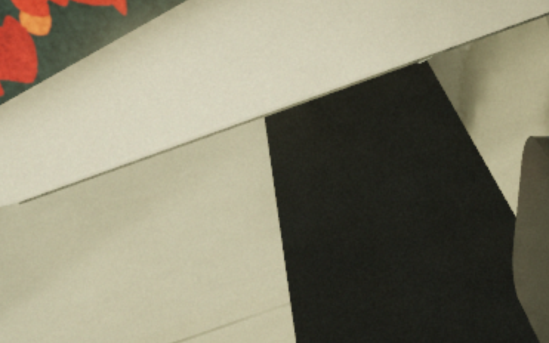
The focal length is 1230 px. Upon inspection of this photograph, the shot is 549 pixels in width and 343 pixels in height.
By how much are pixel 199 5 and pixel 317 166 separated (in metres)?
0.583

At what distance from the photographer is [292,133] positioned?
3.126 ft

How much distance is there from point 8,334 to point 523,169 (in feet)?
3.433

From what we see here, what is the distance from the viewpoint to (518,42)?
1067 millimetres

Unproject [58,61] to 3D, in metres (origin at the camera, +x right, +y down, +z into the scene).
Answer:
(-0.052, -0.026, 0.293)

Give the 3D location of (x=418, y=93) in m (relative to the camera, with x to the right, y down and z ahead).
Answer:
(0.109, -0.059, 0.936)

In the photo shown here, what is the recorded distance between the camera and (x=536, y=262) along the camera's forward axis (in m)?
0.148

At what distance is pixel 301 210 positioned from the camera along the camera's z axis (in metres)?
0.825

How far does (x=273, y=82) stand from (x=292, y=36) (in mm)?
13

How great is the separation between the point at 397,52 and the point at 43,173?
0.096m

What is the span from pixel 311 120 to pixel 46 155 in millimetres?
656

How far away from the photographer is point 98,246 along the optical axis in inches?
44.11

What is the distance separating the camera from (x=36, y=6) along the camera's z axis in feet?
0.941

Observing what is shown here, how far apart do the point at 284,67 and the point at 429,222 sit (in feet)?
1.480

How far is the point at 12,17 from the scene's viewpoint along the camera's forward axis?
0.287 metres

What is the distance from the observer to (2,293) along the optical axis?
3.719 ft

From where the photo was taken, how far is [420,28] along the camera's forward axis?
30.7cm

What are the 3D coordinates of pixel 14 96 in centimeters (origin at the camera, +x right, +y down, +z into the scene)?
(-6.3, -1.8, 29.6)
